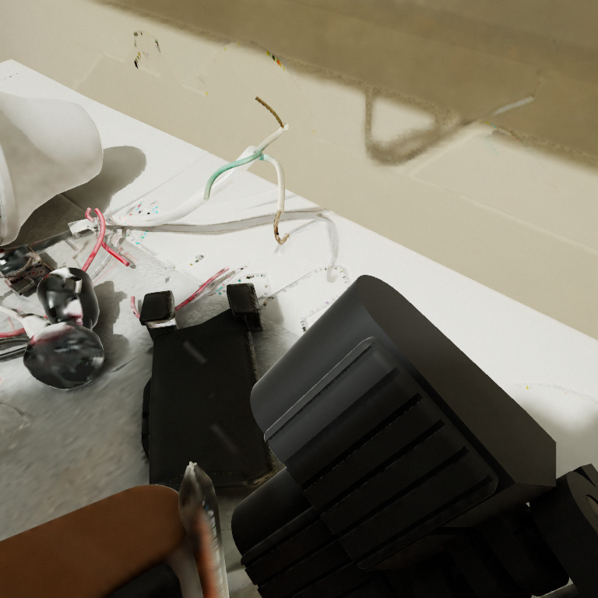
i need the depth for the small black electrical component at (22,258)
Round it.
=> 36 cm
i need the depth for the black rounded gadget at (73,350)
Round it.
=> 28 cm
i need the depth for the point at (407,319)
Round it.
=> 6 cm
